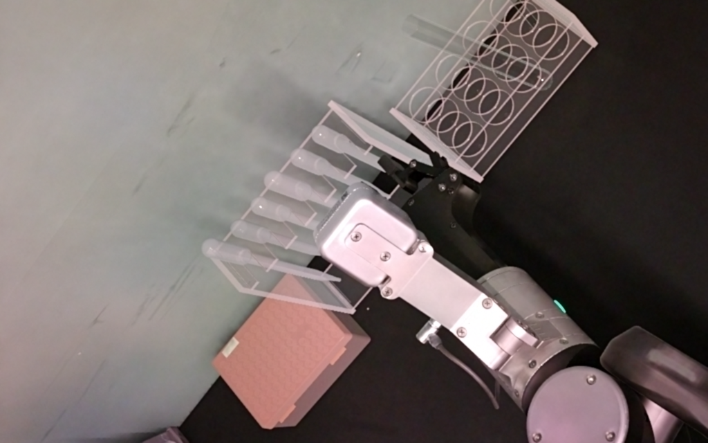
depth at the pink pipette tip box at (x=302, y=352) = 916 millimetres
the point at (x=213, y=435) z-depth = 1008 millimetres
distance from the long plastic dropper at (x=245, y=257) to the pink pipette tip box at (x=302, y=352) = 153 millimetres
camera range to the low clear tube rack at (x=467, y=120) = 902 millimetres
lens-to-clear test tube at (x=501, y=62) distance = 844 millimetres
